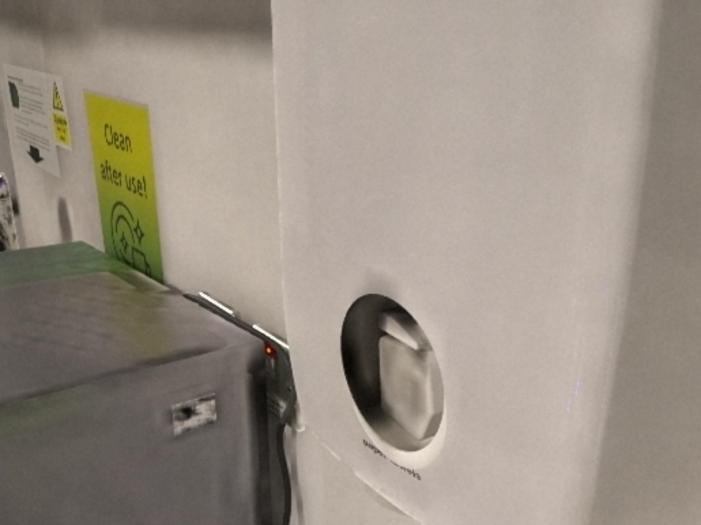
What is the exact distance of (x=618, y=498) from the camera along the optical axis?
304 millimetres

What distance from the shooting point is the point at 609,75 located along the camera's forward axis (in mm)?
249

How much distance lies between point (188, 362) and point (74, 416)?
10.0 cm

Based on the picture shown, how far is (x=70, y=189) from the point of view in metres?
1.193

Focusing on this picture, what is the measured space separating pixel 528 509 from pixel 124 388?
1.375 feet

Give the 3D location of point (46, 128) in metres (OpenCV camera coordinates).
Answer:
(-0.438, -0.190, 1.223)

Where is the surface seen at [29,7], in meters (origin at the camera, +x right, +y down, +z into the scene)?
(-0.438, -0.348, 1.181)

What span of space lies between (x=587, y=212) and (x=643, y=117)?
0.119ft

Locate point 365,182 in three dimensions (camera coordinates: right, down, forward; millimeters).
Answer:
(8, -35, 354)

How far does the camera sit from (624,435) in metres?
0.291

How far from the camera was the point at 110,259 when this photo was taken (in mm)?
963

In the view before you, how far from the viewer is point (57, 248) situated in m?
1.001

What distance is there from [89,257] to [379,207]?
0.697m

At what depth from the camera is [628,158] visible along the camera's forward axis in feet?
0.832

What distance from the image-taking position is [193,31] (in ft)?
2.542

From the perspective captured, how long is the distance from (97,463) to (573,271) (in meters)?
0.493

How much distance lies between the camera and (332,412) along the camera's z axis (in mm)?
424
